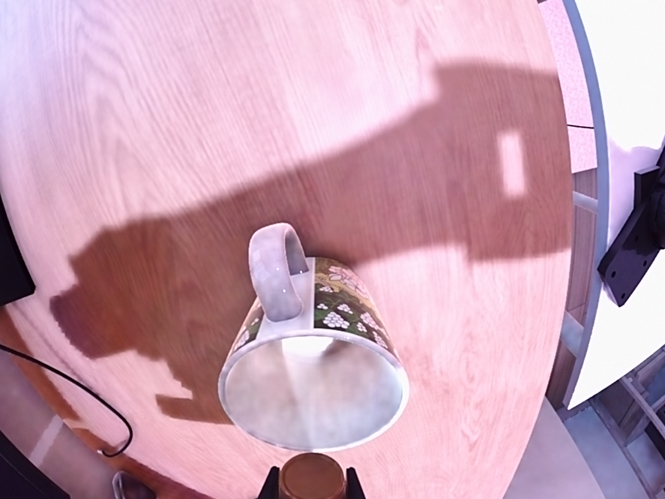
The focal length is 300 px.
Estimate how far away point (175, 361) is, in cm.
21.3
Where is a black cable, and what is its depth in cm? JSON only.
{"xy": [6, 349], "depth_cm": 15.1}
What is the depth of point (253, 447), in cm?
26.6
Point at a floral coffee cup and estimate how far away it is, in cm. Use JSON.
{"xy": [300, 332], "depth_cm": 10.3}
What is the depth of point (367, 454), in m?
0.274
